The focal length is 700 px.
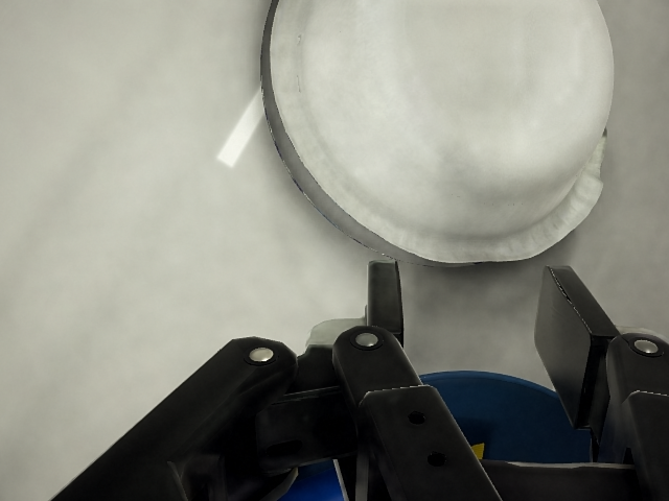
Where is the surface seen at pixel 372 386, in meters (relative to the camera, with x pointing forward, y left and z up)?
(0.111, -0.006, -0.022)

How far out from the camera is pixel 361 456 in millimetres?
106

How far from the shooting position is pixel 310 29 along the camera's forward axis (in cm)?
24.9

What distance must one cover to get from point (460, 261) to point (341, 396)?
14.5cm

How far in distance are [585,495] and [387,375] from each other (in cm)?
3.5

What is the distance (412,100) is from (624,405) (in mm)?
140

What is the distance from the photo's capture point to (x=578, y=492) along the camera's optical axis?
0.09m

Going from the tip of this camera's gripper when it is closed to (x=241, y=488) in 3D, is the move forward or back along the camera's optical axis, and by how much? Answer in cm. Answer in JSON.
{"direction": "back", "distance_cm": 5.1}

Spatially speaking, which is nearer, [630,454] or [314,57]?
[630,454]

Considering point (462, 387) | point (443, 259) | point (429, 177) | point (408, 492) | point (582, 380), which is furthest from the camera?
point (443, 259)

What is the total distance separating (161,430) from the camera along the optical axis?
10.1cm

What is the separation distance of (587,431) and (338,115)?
0.442 ft

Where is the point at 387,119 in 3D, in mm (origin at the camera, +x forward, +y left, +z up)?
(228, -17, 43)

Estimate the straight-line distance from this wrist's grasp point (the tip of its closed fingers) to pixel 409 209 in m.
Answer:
0.08

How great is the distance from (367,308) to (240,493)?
46 mm

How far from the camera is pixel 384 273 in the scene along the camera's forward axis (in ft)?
0.52

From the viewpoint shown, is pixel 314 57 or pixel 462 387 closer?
pixel 462 387

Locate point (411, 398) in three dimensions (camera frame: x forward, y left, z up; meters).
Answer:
(0.101, -0.011, -0.021)

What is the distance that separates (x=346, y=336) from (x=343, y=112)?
12.8 cm

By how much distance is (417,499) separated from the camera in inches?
3.23

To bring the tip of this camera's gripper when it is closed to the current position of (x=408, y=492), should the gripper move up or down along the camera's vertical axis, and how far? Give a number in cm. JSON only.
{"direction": "down", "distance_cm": 1.7}

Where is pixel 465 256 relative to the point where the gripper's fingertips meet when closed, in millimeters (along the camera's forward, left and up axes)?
(88, -17, 10)

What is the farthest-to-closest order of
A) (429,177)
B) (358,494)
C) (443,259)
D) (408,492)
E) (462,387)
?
(443,259)
(429,177)
(462,387)
(358,494)
(408,492)

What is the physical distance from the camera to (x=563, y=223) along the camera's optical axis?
0.28m

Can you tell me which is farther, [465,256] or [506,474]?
[465,256]

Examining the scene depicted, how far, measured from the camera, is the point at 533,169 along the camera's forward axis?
0.775 ft

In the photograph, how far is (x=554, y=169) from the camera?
0.24m
